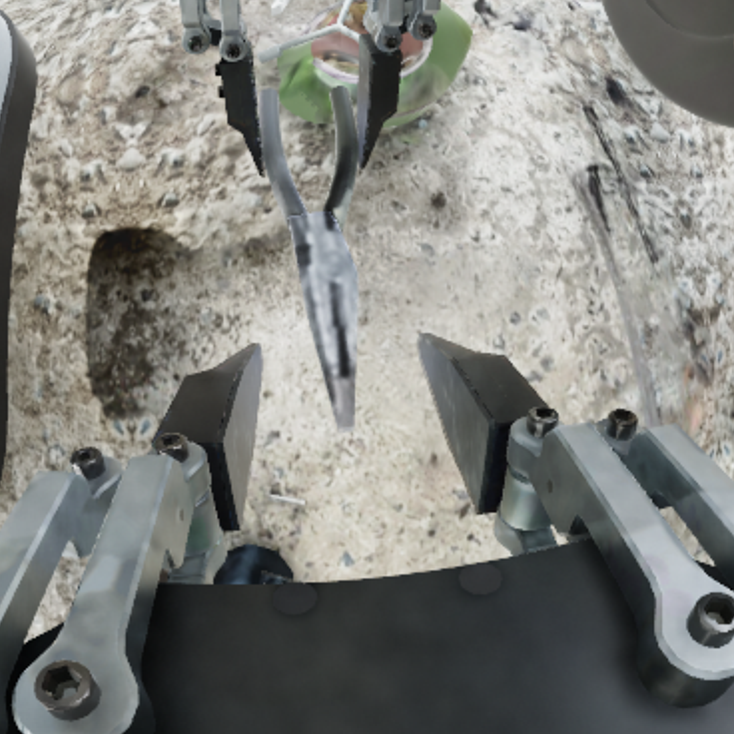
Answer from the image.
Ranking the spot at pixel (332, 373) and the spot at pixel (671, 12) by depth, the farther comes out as the spot at pixel (671, 12).
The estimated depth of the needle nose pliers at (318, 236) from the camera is 174 millimetres.
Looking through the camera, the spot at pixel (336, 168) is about 188 millimetres away.
